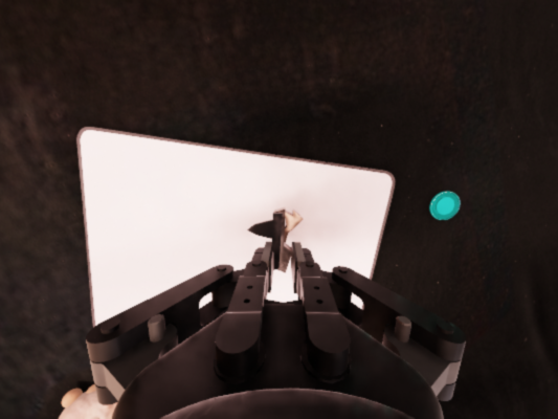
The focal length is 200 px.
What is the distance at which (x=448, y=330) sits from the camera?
0.065 m

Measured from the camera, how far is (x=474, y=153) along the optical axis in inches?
7.40

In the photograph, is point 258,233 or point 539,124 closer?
point 258,233

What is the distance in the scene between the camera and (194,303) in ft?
0.294

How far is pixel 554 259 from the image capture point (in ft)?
0.684

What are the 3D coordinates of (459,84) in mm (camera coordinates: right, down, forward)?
(171, -118, 176)

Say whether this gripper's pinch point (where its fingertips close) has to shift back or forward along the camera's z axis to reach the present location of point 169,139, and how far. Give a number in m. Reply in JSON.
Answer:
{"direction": "forward", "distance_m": 0.040}

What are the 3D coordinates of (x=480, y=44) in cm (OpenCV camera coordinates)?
(18.4, -15.0, 16.8)

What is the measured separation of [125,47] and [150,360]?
0.240 metres

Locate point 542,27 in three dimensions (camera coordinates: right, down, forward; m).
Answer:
(0.239, -0.164, 0.163)

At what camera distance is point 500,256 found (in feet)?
0.688

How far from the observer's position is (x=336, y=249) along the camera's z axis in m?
0.211

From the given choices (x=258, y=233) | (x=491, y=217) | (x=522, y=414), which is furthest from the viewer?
(x=522, y=414)

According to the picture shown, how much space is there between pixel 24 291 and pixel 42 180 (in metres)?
0.132

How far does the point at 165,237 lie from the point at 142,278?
0.056 metres

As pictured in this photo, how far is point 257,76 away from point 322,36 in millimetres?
68

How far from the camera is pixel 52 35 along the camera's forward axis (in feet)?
0.596

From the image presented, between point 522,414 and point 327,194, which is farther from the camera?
point 522,414

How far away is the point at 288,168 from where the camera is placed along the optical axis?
0.195 meters

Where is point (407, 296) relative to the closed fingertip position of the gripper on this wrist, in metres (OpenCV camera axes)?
(0.150, 0.067, 0.071)

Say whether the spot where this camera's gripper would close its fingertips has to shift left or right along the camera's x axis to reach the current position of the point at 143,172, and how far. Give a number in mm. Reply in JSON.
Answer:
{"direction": "left", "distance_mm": 134}

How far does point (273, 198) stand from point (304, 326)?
14.2 cm

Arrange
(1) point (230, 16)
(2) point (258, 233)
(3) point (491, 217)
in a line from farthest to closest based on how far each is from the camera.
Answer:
(3) point (491, 217), (1) point (230, 16), (2) point (258, 233)

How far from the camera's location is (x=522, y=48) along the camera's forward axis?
6.59 inches

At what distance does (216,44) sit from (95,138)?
5.55 inches

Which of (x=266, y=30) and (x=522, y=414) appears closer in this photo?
(x=266, y=30)

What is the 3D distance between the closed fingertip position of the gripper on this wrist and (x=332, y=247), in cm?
8.0
